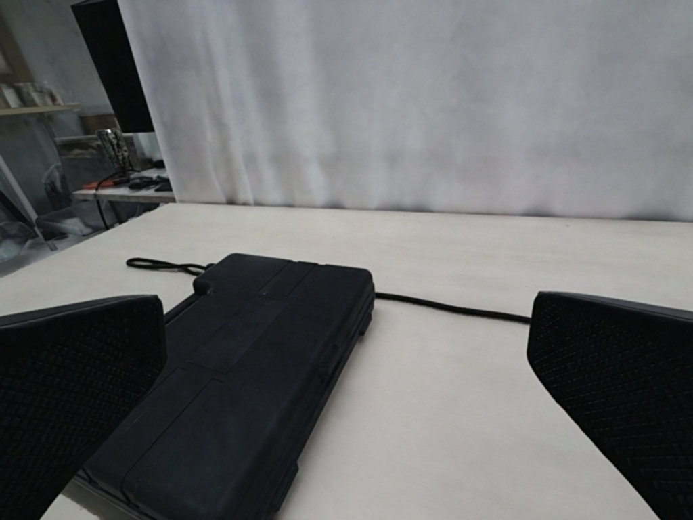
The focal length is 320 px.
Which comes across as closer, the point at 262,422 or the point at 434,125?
the point at 262,422

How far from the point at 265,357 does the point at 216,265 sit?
0.194 meters

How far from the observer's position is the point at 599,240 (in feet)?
1.619

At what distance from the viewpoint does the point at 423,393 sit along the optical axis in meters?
0.285

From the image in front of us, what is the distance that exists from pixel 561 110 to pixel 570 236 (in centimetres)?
20.2

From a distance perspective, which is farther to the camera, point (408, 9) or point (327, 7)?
point (327, 7)

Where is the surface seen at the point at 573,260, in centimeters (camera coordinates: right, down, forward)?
(32.5, 0.0, 45.0)

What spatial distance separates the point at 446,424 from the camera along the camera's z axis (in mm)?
257

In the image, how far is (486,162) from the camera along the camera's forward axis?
1.878 feet

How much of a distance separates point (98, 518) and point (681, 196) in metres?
0.826

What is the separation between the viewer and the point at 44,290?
51.2 cm

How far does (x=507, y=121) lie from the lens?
20.94 inches

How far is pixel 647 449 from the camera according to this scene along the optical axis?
0.054m

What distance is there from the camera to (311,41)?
57.3cm

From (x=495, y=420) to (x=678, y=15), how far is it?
1.876ft

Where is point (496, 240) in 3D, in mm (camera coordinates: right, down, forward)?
(248, -32, 522)

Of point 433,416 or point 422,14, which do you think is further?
point 422,14
